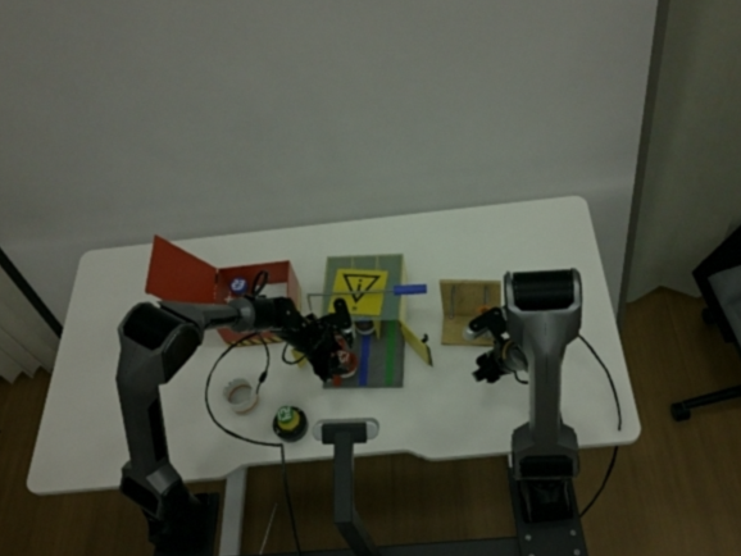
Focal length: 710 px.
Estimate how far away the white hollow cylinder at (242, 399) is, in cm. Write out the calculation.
Real span ≈ 7.8 cm
Opposite edges: (230, 380), (252, 413)
Span in pixels = sqrt((252 - 230)^2 + (413 - 380)^2) = 40 px
Distance from the camera = focal length * real span / span in pixels = 710 * 7.8 / 40 = 138.4 cm
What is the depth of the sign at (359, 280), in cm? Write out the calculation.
Real span ≈ 11.0 cm
Opposite edges: (334, 280), (387, 280)
Span in pixels = 387 - 334 = 53 px
Distance from the camera = focal length * real span / span in pixels = 710 * 11.0 / 53 = 147.4 cm
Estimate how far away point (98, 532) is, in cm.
210.6
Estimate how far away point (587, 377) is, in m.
1.393
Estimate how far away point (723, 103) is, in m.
1.654
